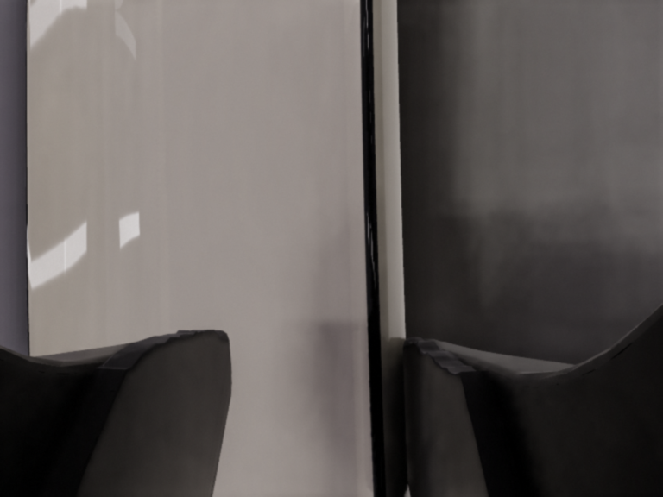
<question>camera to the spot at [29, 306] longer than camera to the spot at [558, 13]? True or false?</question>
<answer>True</answer>
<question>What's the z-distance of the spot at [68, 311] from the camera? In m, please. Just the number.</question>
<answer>0.22</answer>
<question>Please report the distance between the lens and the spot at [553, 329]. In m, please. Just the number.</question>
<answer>0.12</answer>
